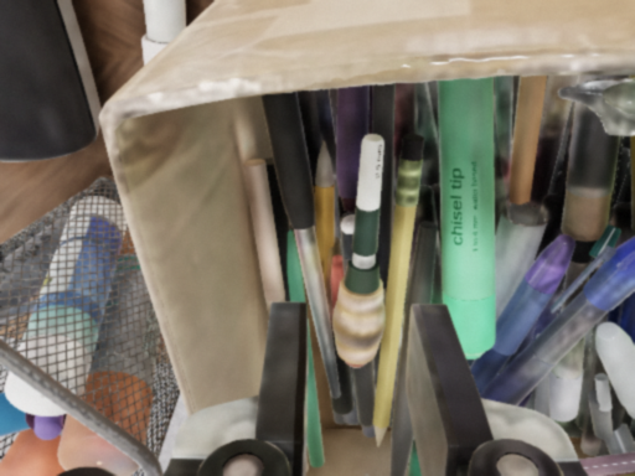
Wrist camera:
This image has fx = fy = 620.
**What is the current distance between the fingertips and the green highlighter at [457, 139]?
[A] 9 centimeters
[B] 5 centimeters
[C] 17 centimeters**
[A]

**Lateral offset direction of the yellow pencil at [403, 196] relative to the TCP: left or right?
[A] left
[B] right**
[B]

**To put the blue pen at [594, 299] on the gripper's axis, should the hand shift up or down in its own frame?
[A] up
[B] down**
[B]

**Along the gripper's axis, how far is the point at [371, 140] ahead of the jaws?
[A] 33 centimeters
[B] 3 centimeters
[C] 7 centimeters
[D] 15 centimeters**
[C]

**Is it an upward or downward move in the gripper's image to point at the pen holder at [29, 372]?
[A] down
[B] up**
[A]

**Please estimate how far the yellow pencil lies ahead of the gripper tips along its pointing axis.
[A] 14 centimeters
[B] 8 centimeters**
[B]

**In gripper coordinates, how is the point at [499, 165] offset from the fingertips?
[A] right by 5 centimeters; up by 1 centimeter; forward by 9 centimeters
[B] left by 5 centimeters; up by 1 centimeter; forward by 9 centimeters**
[A]

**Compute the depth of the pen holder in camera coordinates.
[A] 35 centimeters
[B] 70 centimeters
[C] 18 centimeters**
[C]

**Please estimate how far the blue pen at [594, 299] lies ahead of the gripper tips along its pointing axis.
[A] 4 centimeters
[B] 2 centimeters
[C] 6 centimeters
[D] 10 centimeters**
[C]

